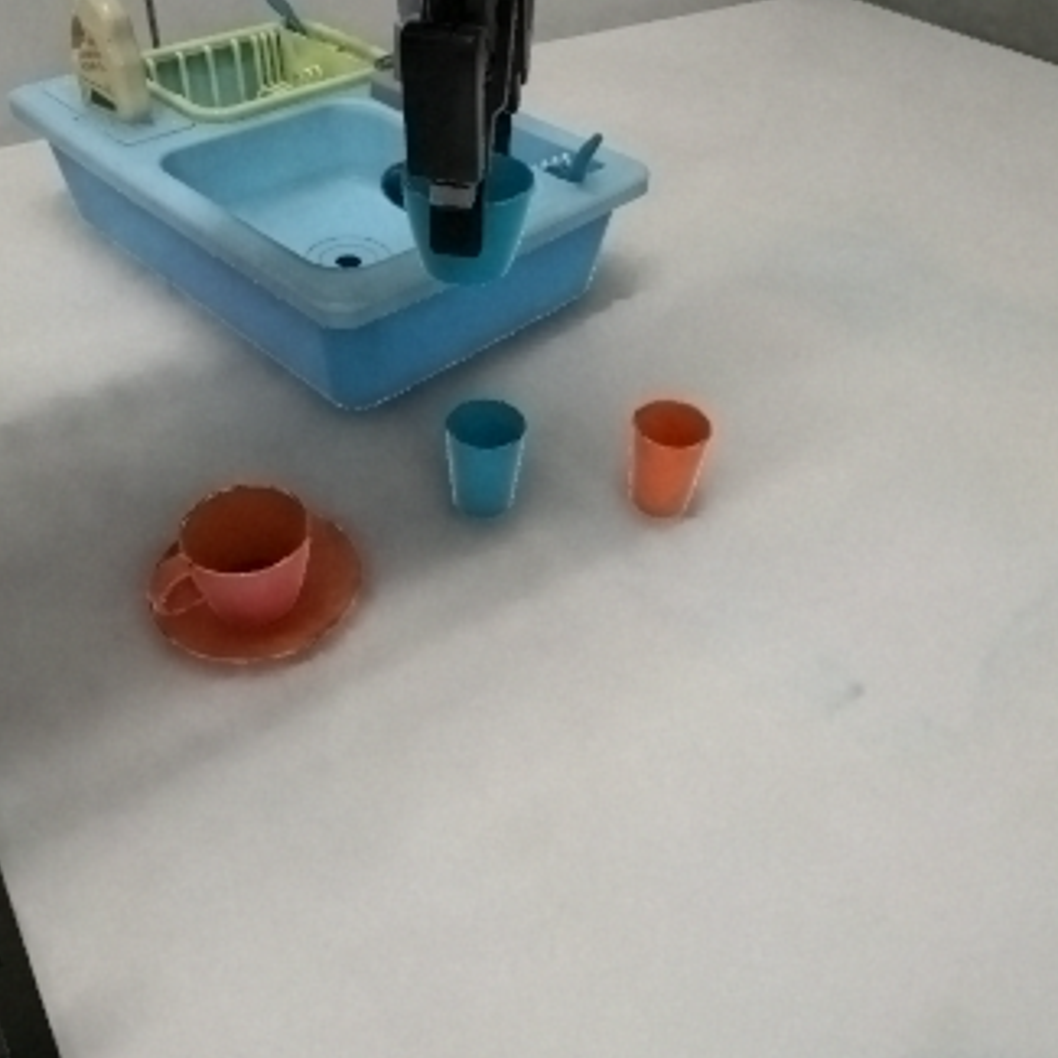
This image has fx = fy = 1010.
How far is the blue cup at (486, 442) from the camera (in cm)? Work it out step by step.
Physical span ≈ 6.1 cm
Endpoints: (486, 401), (486, 517)
Apparent span = 517 - 401 = 116 px
Distance from the camera = focal length * physical span / apparent span = 1010 * 6.1 / 116 = 53.1 cm
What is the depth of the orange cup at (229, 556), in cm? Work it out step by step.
Physical span ≈ 6.2 cm
Endpoints: (220, 618), (241, 485)
Apparent span = sqrt((241 - 220)^2 + (618 - 485)^2) = 135 px
Distance from the camera = focal length * physical span / apparent span = 1010 * 6.2 / 135 = 46.4 cm
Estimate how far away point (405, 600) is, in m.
0.483
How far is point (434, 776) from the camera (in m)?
0.410
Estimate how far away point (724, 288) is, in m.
0.727
